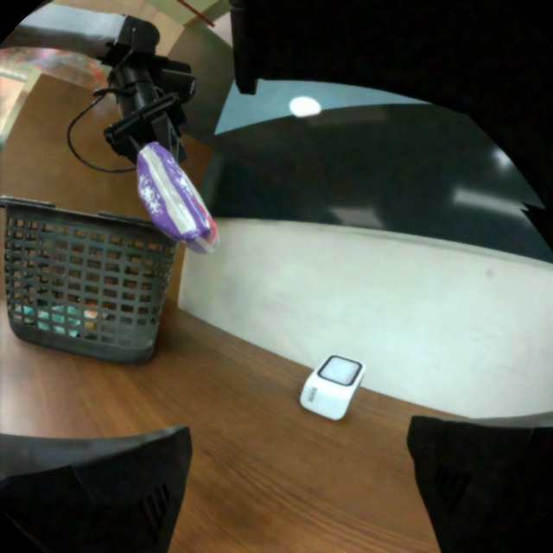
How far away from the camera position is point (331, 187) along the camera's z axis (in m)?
0.681

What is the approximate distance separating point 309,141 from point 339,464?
846 mm

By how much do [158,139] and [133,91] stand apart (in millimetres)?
87

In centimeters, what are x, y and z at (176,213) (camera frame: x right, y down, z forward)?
(-9.8, -6.2, 22.6)

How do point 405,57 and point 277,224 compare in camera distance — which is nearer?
point 405,57

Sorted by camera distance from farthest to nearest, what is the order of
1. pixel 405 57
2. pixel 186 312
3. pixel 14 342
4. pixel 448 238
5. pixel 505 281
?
1. pixel 186 312
2. pixel 448 238
3. pixel 505 281
4. pixel 14 342
5. pixel 405 57

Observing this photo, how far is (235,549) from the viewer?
119 mm

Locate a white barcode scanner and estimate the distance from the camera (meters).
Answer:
(329,391), 0.397 meters

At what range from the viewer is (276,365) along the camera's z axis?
603 millimetres

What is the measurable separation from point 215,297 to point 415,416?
824 millimetres

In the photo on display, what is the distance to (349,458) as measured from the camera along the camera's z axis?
0.913 feet

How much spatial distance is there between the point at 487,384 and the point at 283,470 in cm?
47.8

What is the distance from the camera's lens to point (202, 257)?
3.002 feet

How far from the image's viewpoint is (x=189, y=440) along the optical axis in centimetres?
7.6

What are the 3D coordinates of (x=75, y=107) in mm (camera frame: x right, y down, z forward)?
(-637, -536, 472)

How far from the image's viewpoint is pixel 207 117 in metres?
1.094

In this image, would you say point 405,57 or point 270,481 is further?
point 270,481

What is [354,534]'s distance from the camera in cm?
14.4

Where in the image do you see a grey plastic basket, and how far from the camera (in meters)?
(136, 328), 0.393 meters
